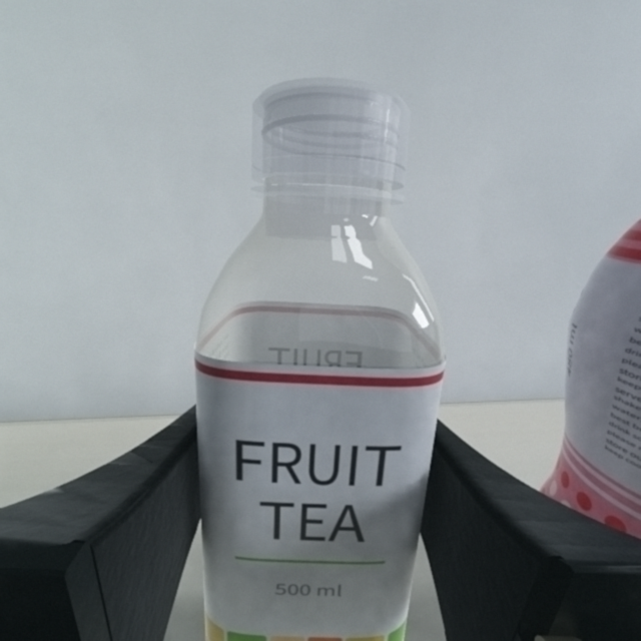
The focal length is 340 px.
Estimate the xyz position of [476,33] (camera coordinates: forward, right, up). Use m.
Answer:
(0.234, 0.106, 0.195)

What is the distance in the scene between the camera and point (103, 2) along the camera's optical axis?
0.21 metres

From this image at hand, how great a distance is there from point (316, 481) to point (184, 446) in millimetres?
33

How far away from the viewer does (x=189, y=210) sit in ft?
0.81

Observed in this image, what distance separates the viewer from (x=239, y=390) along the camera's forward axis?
73 millimetres

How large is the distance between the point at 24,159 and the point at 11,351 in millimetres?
141

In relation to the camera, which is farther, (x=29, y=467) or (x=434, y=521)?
(x=29, y=467)

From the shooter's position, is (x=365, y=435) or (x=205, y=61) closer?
(x=365, y=435)

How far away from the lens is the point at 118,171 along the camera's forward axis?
0.770 feet

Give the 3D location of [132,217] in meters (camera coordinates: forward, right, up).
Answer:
(0.245, -0.133, 0.073)

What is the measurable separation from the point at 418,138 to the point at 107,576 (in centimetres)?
28.2

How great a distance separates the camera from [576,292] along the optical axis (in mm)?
307

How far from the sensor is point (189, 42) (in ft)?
0.71

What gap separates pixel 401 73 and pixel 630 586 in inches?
11.02

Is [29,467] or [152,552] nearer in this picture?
[152,552]

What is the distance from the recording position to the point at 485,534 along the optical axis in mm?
65

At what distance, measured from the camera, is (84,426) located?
276 millimetres
